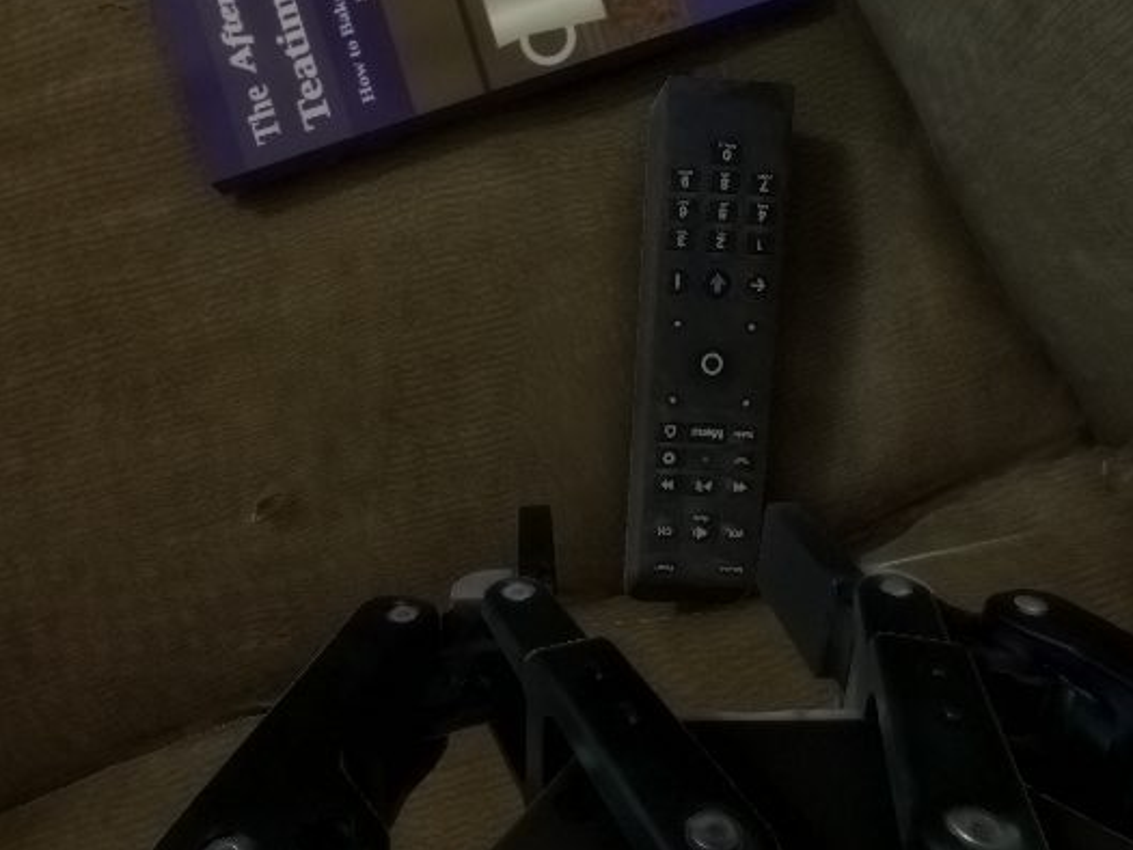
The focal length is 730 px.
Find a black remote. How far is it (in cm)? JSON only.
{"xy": [719, 449], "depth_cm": 25.4}
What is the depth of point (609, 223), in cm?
26.9
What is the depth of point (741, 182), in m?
0.244
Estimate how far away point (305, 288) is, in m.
0.277
